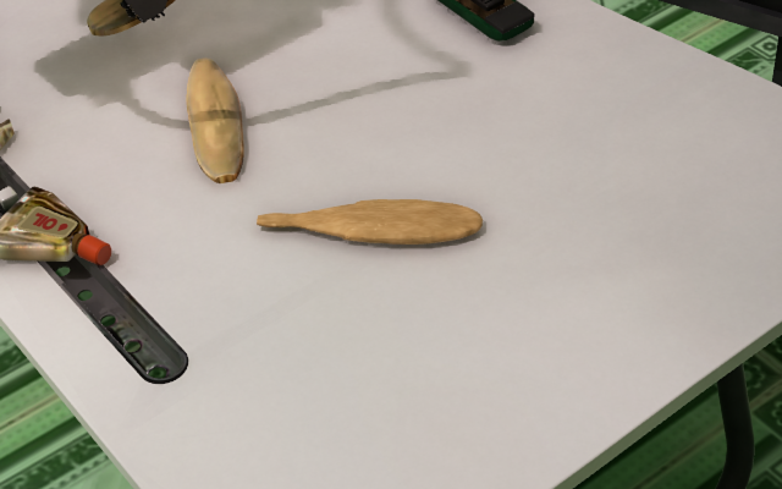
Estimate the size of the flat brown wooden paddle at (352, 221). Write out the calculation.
Real size ≈ 10.9 cm
Opposite edges: (256, 221), (482, 221)
Size in pixels = 482 − 256 = 226 px
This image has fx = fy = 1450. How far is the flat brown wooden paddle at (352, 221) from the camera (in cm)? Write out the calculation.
Depth = focal length × real size / size in pixels = 1450 × 10.9 / 226 = 69.9 cm
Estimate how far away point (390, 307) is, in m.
0.663
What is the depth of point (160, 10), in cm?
78.5
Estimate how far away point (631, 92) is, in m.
0.760
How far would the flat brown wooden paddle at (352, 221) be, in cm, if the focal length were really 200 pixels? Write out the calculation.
Depth = focal length × real size / size in pixels = 200 × 10.9 / 226 = 9.6 cm
